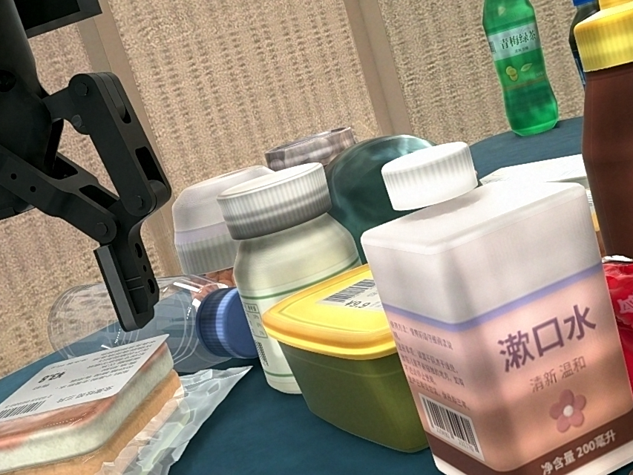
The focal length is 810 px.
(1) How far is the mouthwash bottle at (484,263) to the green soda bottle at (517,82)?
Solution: 78.3 centimetres.
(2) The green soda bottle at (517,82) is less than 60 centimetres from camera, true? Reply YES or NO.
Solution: NO.
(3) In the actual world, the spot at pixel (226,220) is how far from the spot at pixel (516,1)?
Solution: 67.2 centimetres.
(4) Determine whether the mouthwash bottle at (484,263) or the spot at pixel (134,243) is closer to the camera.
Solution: The mouthwash bottle at (484,263).
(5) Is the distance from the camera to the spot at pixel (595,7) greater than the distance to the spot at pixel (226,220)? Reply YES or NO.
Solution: YES.
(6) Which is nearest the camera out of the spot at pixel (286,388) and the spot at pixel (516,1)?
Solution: The spot at pixel (286,388).
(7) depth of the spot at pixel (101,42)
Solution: 135.1 centimetres.
